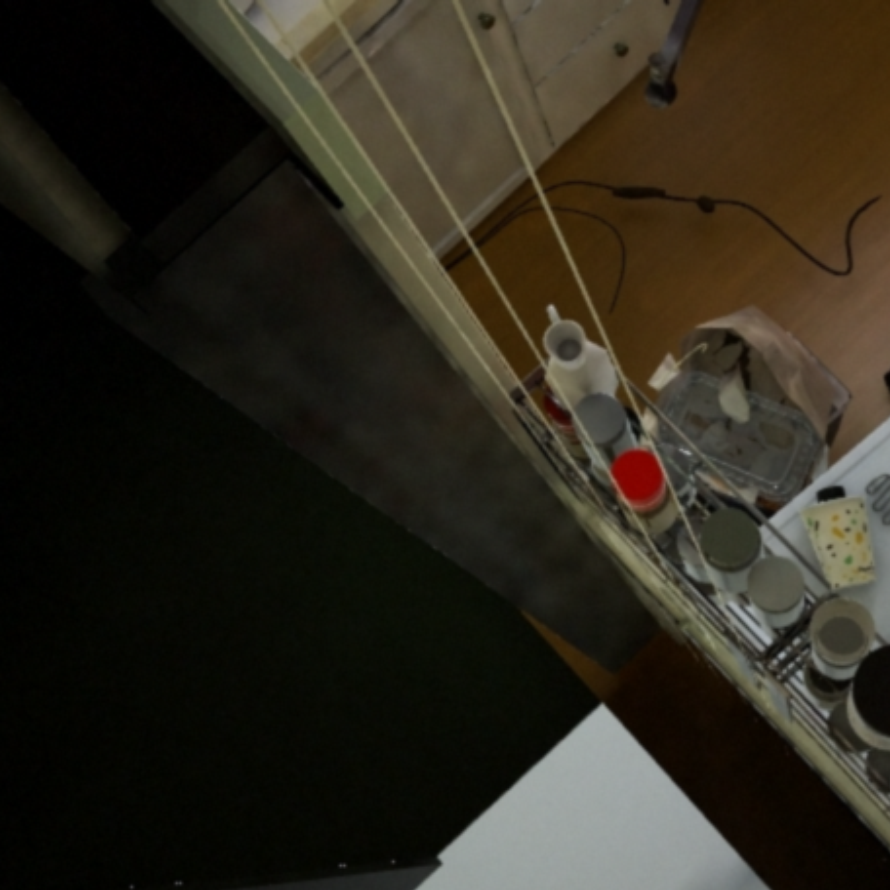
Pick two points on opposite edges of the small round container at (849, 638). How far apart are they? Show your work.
True size ~ 4.5 cm
Edges: (809, 638), (874, 638)
Size in the image = 874 - 809 = 65 px
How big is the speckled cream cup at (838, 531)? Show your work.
True size ~ 11.5 cm
Edges: (831, 499), (850, 587)
Size in the image = sqrt((850 - 831)**2 + (587 - 499)**2) = 90 px
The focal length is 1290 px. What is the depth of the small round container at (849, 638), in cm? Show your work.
Depth = focal length * true size / size in the image = 1290 * 4.5 / 65 = 89.3 cm
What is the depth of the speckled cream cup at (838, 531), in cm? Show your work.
Depth = focal length * true size / size in the image = 1290 * 11.5 / 90 = 164.8 cm
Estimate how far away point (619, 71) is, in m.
2.997
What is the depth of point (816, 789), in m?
2.586
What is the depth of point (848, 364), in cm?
280.8
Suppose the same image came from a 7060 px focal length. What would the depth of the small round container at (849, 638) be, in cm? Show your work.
Depth = focal length * true size / size in the image = 7060 * 4.5 / 65 = 488.8 cm
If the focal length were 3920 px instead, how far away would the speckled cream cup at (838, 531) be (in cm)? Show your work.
Depth = focal length * true size / size in the image = 3920 * 11.5 / 90 = 500.9 cm
